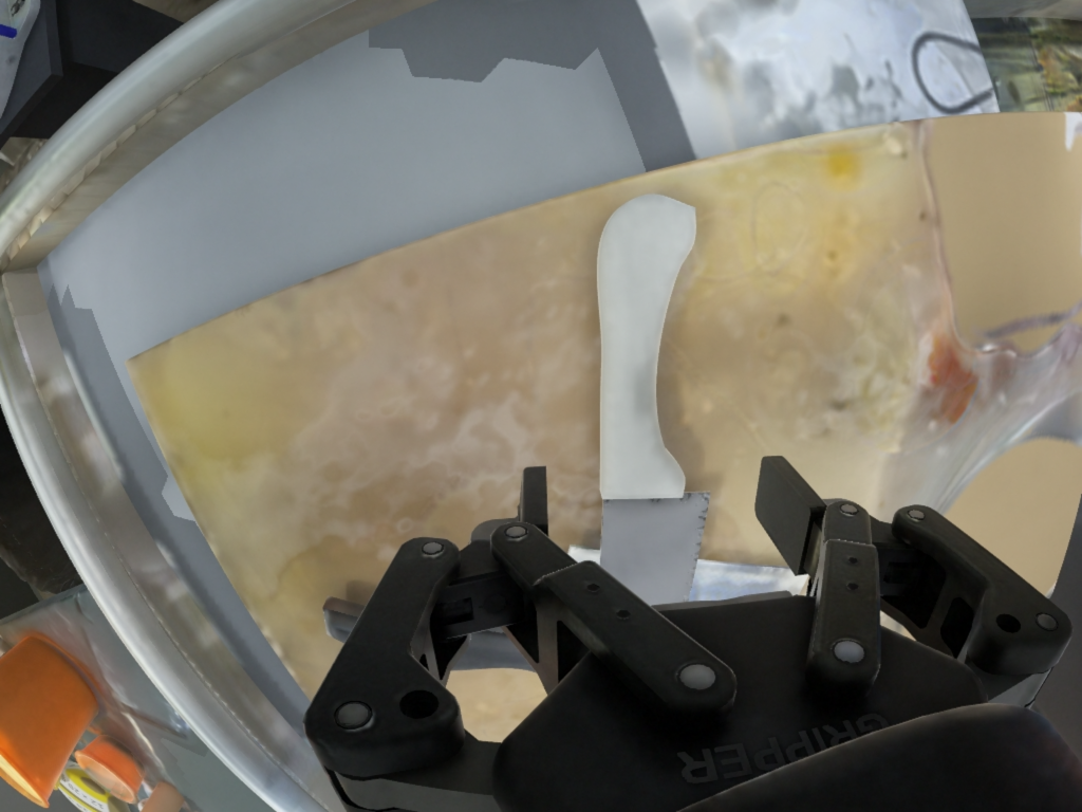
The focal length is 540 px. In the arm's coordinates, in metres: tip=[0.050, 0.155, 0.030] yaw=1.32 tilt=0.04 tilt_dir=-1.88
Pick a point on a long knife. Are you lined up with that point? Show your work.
Long knife: at (641, 234)
Spot straight below the gripper: (633, 424)
Offset right in the picture ~ 0.003 m
Offset up in the picture ~ 0.077 m
Picture right, in the arm's axes = (cos(yaw), sin(yaw)) = (cos(1.32), sin(1.32)) = (0.248, 0.969)
Picture up, in the arm's axes = (-sin(yaw), cos(yaw)) = (-0.969, 0.248)
Move = offset right * picture right + offset up * picture up = 0.003 * (0.248, 0.969) + 0.077 * (-0.969, 0.248) = (-0.074, 0.022) m
Goal = tip + move = (0.050, 0.155) + (-0.074, 0.022) = (-0.024, 0.177) m
Length of the move = sqrt((-0.074)**2 + 0.022**2) = 0.077 m
Lined up (within 0.02 m)? 0.077 >= 0.02, so no
